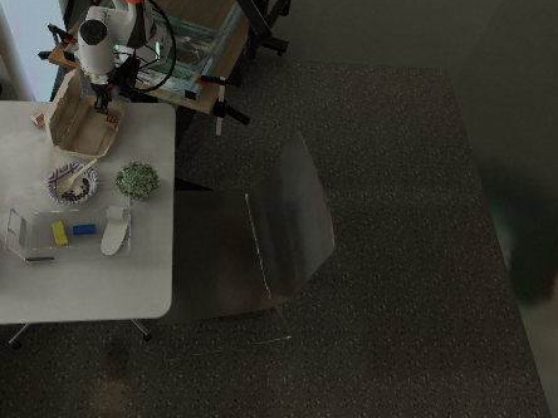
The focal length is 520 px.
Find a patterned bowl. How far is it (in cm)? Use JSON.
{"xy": [65, 171], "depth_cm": 159.5}
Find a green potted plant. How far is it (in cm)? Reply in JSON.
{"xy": [133, 172], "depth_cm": 151.7}
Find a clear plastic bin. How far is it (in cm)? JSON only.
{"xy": [25, 237], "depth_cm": 147.0}
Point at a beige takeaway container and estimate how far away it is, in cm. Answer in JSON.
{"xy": [78, 136], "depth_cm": 169.4}
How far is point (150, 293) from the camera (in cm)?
143.7
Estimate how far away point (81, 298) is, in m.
1.410
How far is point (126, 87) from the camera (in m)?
1.471
